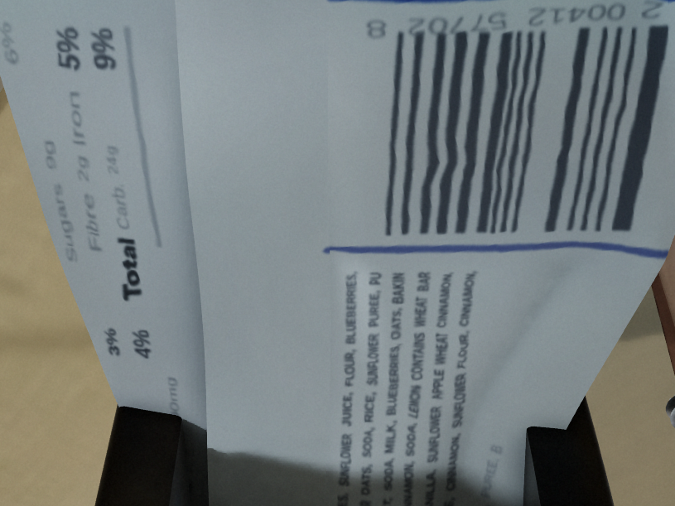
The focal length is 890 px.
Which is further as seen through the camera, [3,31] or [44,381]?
[44,381]

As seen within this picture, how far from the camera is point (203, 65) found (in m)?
0.07

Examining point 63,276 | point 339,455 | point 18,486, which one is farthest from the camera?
point 18,486

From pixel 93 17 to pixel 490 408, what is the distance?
0.181ft

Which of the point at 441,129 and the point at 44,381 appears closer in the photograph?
the point at 441,129

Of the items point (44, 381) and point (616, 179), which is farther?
point (44, 381)

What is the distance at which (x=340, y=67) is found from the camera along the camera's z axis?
0.07 meters

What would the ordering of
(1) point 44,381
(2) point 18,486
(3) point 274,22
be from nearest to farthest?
(3) point 274,22, (1) point 44,381, (2) point 18,486

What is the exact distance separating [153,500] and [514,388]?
0.126 feet

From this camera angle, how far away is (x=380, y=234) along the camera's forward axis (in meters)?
0.09

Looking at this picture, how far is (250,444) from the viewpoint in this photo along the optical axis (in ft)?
0.31

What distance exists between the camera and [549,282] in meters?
0.09

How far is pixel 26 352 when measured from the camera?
291 mm

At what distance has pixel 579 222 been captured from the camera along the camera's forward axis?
8.5cm

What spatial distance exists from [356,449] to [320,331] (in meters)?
0.01

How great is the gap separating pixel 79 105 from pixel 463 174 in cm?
3.5

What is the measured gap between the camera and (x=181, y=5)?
2.90 inches

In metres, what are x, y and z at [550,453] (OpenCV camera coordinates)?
(0.022, 0.021, 0.091)

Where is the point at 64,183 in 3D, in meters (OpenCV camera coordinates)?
(-0.026, -0.007, 0.083)

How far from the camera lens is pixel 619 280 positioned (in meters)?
0.09

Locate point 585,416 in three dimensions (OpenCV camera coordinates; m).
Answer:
(0.026, 0.017, 0.095)

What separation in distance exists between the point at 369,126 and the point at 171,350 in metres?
0.03
